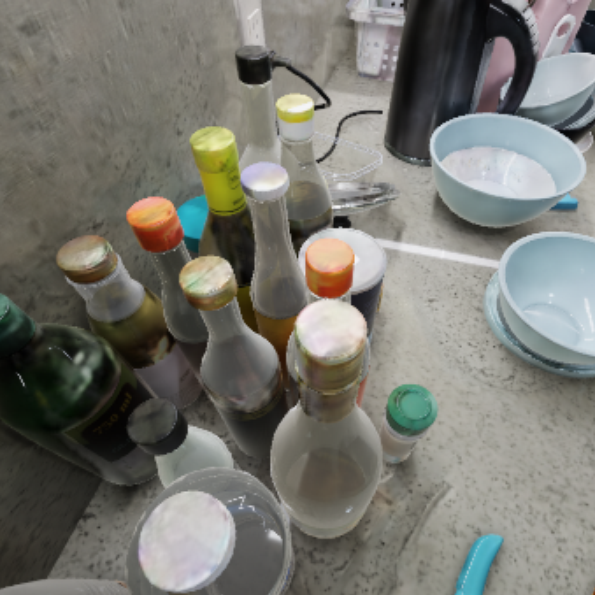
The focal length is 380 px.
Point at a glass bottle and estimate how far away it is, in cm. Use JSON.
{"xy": [311, 453], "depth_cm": 21.6}
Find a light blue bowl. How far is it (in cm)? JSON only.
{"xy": [555, 279], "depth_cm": 50.7}
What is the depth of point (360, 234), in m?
0.393
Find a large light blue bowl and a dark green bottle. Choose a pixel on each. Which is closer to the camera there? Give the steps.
Large light blue bowl: at (504, 132), depth ~ 62.5 cm
Dark green bottle: at (34, 394), depth ~ 24.3 cm
Compare the depths: 24.3 < 62.5
Answer: dark green bottle
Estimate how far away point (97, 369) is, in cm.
26.9
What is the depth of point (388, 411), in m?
0.313
